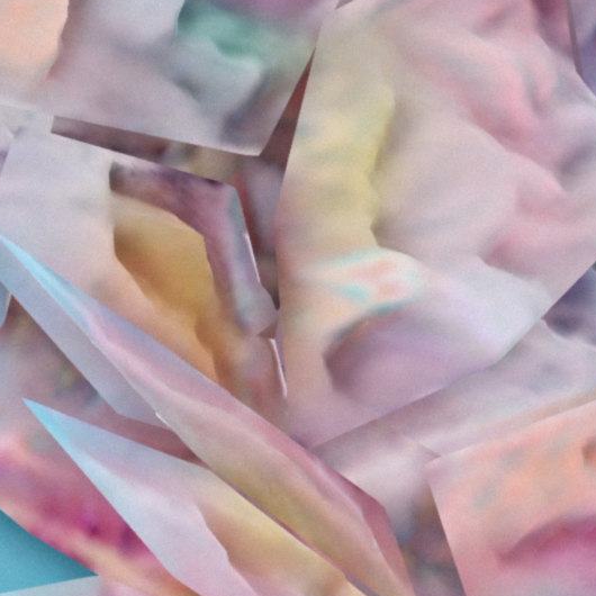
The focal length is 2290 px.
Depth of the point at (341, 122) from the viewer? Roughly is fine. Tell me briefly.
The scene depth at the point at (341, 122) is 13 inches.

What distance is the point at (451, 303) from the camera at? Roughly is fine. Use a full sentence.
The point at (451, 303) lies at roughly 12 inches from the camera.

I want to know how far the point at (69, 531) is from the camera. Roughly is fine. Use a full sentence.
The distance from the camera to the point at (69, 531) comes out to 13 inches.

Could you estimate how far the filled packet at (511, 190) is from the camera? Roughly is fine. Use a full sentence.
Relative to the camera, the filled packet at (511, 190) sits at a depth of 12 inches.

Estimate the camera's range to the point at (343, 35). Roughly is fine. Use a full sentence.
The estimated depth of the point at (343, 35) from the camera is 13 inches.

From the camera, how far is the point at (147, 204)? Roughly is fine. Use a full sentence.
From the viewpoint of this photo, the point at (147, 204) is 13 inches away.

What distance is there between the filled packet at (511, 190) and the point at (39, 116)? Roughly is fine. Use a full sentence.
Going straight from the filled packet at (511, 190) to the point at (39, 116) covers 3 inches.

